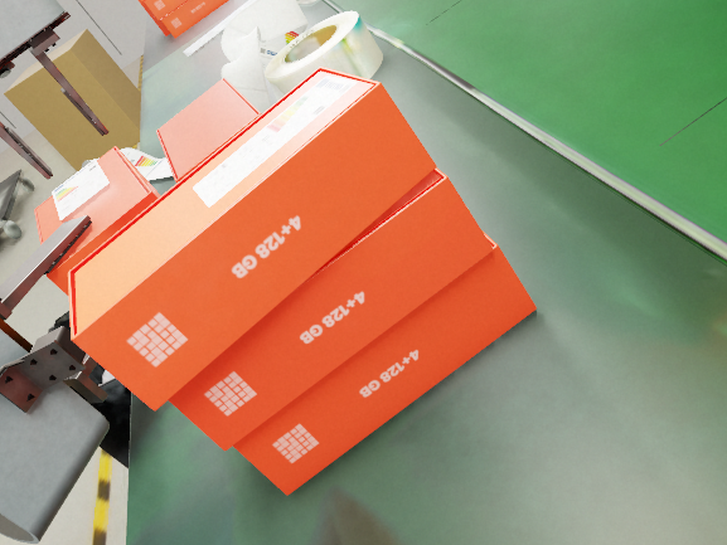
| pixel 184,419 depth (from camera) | 55.2cm |
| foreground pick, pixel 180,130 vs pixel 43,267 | Pixel 43,267 |
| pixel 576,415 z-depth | 36.2cm |
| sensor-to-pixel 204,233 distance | 33.4cm |
